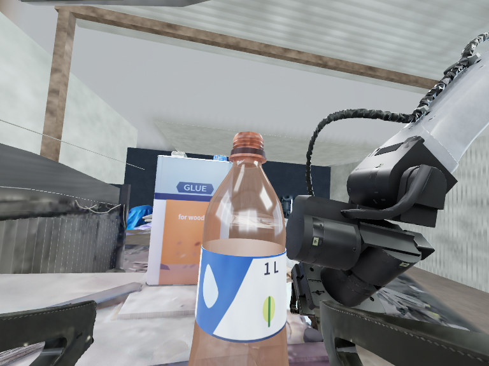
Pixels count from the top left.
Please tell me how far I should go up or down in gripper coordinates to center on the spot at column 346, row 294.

down: 6.3 cm

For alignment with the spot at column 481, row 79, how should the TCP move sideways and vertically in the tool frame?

right: 27.6 cm, up: 18.2 cm

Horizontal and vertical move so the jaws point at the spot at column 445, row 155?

right: 21.7 cm, up: 9.4 cm

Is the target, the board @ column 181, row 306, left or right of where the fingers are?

left

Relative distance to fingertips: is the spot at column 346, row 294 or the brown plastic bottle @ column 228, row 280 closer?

the brown plastic bottle @ column 228, row 280

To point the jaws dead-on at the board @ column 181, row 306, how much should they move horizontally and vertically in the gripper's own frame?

left: 10.6 cm, down: 15.3 cm

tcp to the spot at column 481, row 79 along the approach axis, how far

11.3 cm

